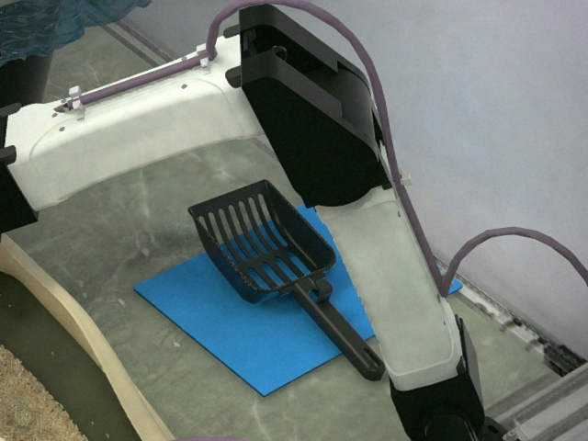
**depth check: the surface at (50, 162) vs the black slotted litter scoop at (281, 208), which is farther**
The black slotted litter scoop at (281, 208).

**Tell me how far into the scene the surface at (441, 391) sits, measured from the camera. No need to be exact.**
6 feet.

**How far is the surface at (222, 285) from where the picture was taken? No need to be exact.**
7 feet.

